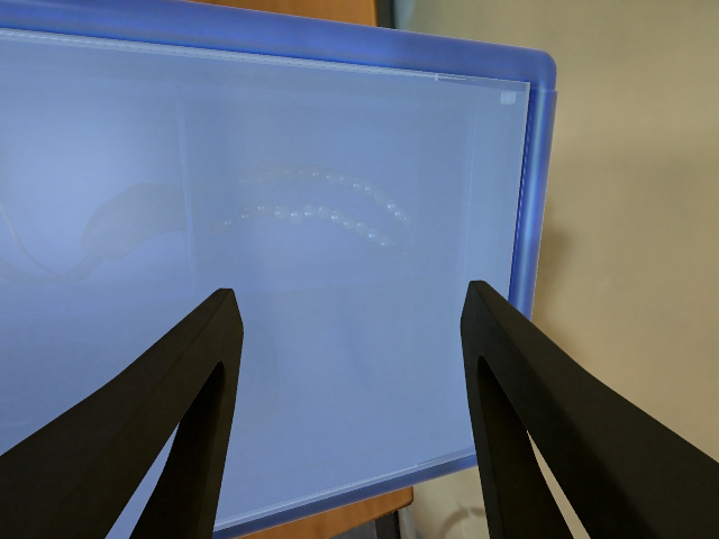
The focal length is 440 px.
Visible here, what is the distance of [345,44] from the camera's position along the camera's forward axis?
0.096m

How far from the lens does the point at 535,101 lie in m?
0.117

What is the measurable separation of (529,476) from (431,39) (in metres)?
0.096

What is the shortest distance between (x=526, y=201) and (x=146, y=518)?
115mm

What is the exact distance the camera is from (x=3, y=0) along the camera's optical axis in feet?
0.241

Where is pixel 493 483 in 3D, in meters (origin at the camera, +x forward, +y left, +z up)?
(0.076, -0.023, -0.037)

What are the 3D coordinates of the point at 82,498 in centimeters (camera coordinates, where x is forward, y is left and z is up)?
(4.5, 2.8, -2.3)

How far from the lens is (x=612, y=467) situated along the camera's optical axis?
43 mm

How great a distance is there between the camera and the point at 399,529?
23.43 inches

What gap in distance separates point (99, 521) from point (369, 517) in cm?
34.1

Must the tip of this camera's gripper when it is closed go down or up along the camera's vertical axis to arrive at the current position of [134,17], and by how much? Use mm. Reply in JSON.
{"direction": "up", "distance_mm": 54}

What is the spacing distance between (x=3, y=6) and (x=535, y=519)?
123mm

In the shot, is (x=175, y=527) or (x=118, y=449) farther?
(x=175, y=527)

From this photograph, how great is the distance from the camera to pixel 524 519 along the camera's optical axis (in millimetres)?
72

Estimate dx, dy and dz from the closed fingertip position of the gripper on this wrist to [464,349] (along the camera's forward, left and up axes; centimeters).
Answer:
(-0.2, -2.4, -0.9)

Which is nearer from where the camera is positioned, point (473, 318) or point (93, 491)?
point (93, 491)

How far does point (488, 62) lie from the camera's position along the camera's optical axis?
0.362ft

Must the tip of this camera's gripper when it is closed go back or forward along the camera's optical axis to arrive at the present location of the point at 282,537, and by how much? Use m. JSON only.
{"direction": "forward", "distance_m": 0.222}

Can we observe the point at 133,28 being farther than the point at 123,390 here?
Yes

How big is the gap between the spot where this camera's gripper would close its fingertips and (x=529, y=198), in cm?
6.4

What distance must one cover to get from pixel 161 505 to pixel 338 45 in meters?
0.097

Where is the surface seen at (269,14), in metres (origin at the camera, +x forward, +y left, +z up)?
(0.092, 0.019, 0.053)

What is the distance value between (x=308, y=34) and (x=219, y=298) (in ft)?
0.191

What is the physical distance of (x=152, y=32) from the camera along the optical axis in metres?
0.082

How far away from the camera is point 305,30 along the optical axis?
93 millimetres

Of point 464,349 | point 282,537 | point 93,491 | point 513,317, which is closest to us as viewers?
point 93,491

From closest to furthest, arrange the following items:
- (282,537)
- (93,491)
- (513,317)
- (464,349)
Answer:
(93,491)
(513,317)
(464,349)
(282,537)
